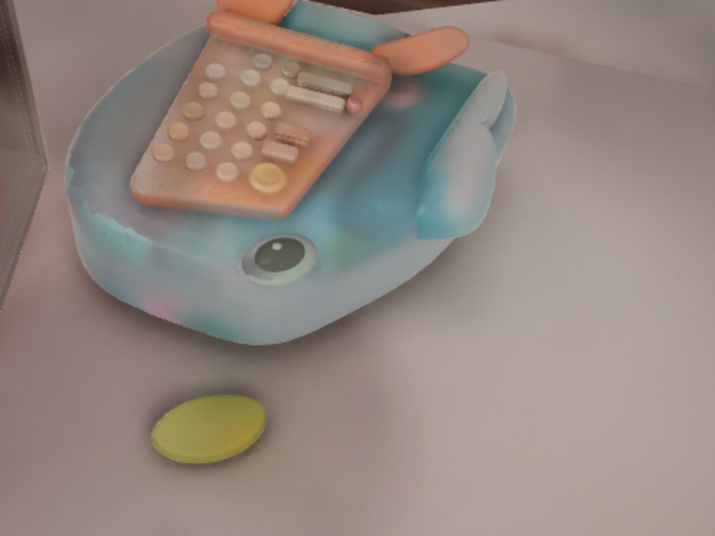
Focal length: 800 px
What's the distance from my viewpoint to the spot at <471, 197>, in cm? No need to be exact. Answer in JSON. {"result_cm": 36}
What's the distance from my viewpoint to the yellow-green oval toy located at <203, 434>, in cm? No need to be exact. Answer in JSON. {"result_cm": 34}
What's the distance from my viewpoint to the toy phone located at <216, 163>, in cm? No need to be exact. Answer in JSON. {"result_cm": 34}
What's the distance from my viewpoint to the spot at <389, 485>, in cm? No need to be exact. Answer in JSON. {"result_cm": 35}
What's the distance from my viewpoint to the spot at <211, 140>, in cm? No need to be exact. Answer in JSON. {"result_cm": 34}
What's the distance from my viewpoint to the spot at <552, 83>, in cm? No need to be exact. Answer in JSON. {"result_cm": 53}
Please tell me the depth of the spot at <471, 449> as seen from the camera. (Unit: cm) No need to be exact. Answer in JSON. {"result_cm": 37}
Quick one: depth of the spot at <533, 446>, in cm? No need to be exact. Answer in JSON. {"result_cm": 38}
